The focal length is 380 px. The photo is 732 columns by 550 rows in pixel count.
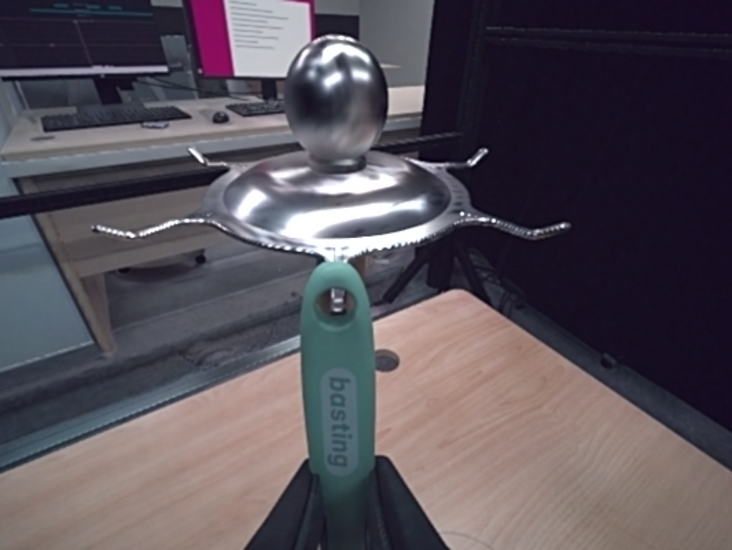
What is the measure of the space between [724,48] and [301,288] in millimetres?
1540

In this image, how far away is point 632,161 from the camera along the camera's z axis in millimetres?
1252

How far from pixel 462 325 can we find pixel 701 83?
1.07 m

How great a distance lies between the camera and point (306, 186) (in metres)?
0.10

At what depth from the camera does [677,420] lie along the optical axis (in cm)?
122.4

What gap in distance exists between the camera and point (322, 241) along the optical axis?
0.09 metres

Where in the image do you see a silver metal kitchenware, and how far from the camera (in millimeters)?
[272, 204], 100 millimeters

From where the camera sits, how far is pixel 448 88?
1.40m

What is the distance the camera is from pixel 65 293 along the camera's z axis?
1.22 metres

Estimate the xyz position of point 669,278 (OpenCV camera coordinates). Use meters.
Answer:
(0.949, 0.010, 1.180)

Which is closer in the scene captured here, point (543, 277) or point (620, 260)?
point (620, 260)

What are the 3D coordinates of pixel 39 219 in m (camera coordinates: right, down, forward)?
(-0.944, -0.161, 1.078)

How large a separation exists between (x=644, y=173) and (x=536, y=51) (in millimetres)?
651

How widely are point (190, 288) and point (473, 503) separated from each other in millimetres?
1650

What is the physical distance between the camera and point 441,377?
0.56 m

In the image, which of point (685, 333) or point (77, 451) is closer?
point (77, 451)

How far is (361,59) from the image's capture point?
0.315 feet
